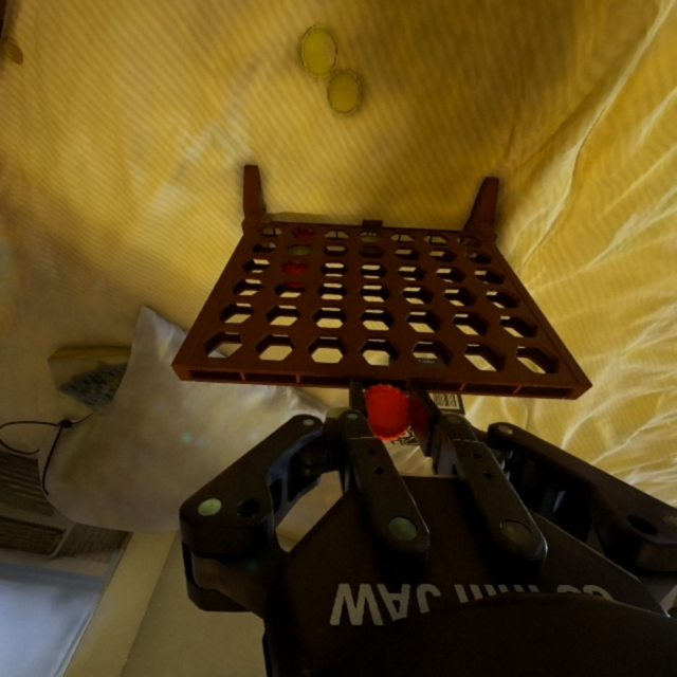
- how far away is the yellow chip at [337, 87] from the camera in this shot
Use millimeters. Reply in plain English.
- Relative to the camera, the yellow chip at [337, 87] sits at a depth of 259mm.
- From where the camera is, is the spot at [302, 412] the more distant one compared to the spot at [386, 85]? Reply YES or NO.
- YES
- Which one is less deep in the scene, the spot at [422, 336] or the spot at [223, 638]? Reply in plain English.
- In this photo, of the spot at [422, 336] and the spot at [223, 638], the one closer to the camera is the spot at [422, 336].
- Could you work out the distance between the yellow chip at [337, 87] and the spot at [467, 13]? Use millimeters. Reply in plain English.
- The 3D distance between the yellow chip at [337, 87] and the spot at [467, 13] comes to 110mm.
